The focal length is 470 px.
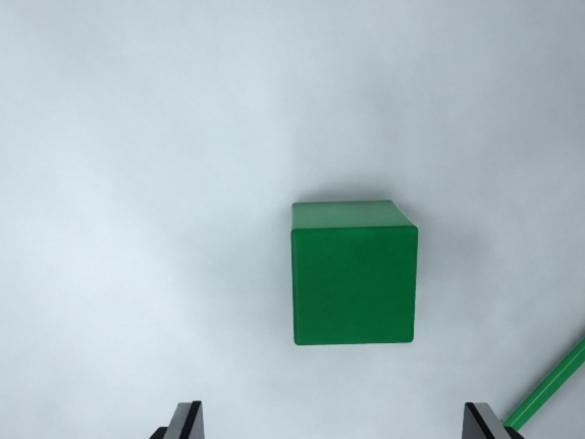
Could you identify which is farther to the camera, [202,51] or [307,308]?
[202,51]

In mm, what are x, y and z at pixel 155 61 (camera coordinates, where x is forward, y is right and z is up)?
(212, -61, 71)

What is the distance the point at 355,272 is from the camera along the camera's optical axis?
184mm

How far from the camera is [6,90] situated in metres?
0.216

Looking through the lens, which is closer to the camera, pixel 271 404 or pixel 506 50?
pixel 506 50

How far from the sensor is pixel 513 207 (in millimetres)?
229

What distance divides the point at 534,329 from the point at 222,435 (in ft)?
0.584

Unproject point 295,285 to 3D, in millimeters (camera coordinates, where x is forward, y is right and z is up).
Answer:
(186, 1, -26)

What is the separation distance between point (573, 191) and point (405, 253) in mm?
106

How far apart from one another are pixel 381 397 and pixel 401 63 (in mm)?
173

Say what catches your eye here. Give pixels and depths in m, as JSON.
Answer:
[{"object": "green block", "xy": [342, 243], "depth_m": 0.181}, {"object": "green tube", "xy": [536, 399], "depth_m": 0.248}]

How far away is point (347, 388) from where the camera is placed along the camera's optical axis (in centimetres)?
25.5

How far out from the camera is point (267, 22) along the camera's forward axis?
0.208 m

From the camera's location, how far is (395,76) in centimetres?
21.4

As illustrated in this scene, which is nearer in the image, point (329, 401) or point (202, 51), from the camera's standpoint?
point (202, 51)

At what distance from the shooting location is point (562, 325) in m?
0.245

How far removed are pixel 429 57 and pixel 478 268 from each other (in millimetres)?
105

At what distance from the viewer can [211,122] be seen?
0.719 feet
